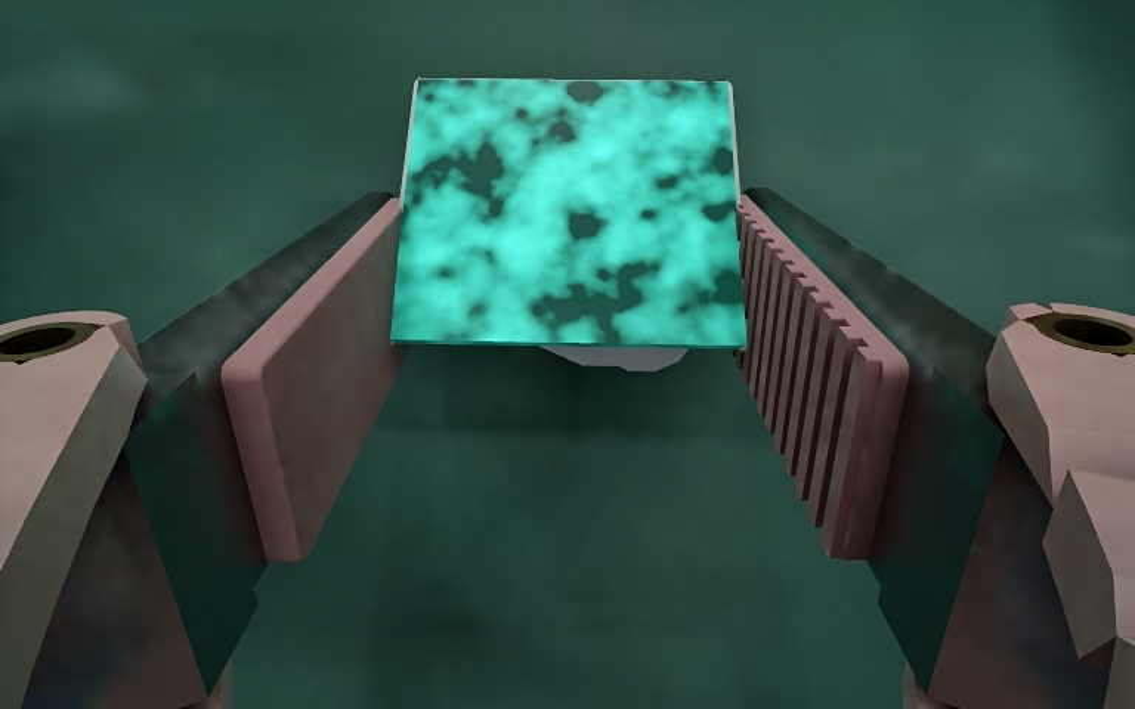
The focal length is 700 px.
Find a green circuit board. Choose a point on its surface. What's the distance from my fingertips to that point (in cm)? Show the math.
Where the fingertips would meet: at (568, 255), depth ≈ 10.9 cm
Green circuit board: at (642, 225), depth ≈ 9.5 cm
Forward = object depth − fingertip depth = 9.5 − 10.9 = -1.4 cm
Right of the fingertips ≈ 1.0 cm
Down from the fingertips ≈ -0.2 cm
Distance = √(forward² + right² + down²) = √((-1.4)² + 1.0² + (-0.2)²) = 1.7 cm
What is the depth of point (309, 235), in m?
0.08
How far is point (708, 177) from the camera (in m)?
0.10
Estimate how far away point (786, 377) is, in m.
0.07
